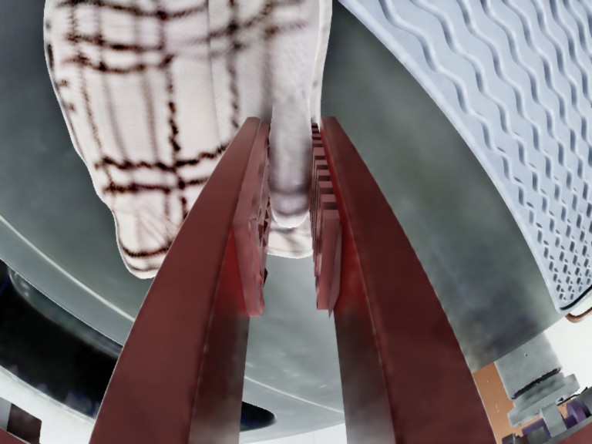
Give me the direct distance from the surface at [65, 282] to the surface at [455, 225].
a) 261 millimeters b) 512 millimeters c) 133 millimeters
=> a) 261 millimeters
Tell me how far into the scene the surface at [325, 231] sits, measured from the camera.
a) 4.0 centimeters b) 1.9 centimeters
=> a) 4.0 centimeters
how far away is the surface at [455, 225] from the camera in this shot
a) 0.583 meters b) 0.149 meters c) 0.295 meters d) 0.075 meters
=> b) 0.149 meters
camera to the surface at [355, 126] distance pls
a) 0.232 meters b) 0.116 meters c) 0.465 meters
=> b) 0.116 meters
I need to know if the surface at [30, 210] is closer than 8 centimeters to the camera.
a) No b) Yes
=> a) No
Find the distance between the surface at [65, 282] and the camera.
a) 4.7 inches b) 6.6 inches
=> b) 6.6 inches
